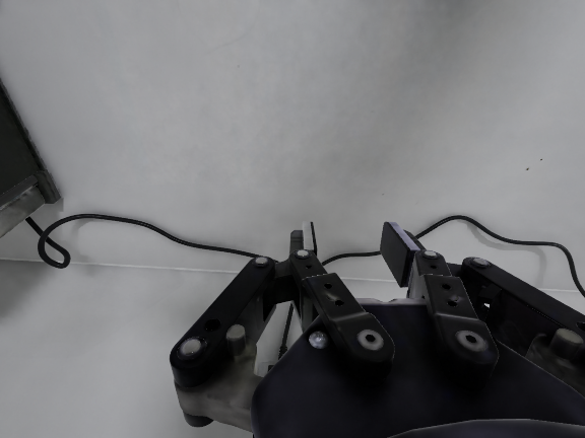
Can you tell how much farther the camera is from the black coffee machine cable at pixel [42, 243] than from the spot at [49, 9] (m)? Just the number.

0.088

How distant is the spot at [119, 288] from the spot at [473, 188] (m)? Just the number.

0.588

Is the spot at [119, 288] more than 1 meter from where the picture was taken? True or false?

False

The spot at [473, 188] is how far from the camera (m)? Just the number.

0.412

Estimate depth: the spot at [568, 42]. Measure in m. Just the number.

0.298

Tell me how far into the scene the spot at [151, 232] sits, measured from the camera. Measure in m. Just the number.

0.442

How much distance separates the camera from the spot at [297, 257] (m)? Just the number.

0.119

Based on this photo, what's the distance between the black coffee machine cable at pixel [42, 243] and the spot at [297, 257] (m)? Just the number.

0.404

